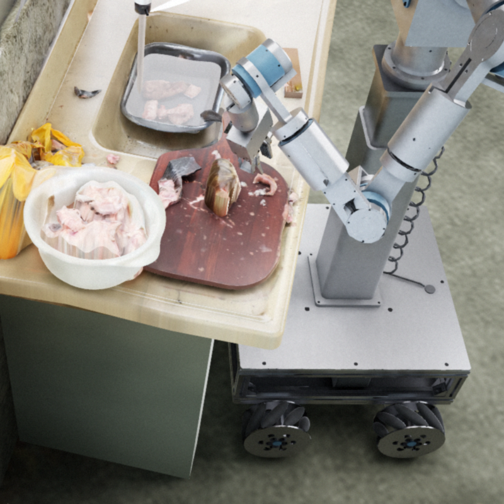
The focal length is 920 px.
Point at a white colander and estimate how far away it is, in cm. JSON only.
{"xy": [71, 273], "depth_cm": 165.6}
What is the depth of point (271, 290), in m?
1.726
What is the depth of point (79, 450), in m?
2.444
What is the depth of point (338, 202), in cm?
149.1
